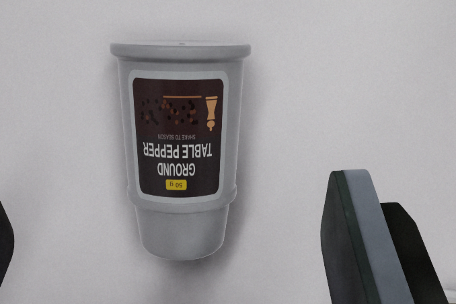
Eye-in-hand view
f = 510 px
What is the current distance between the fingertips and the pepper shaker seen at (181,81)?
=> approximately 1.8 inches
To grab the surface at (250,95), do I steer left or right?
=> right
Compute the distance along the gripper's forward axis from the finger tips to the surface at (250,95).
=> approximately 3.1 inches
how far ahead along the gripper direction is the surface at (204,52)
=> approximately 1.9 inches
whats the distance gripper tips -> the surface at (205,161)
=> approximately 1.9 inches
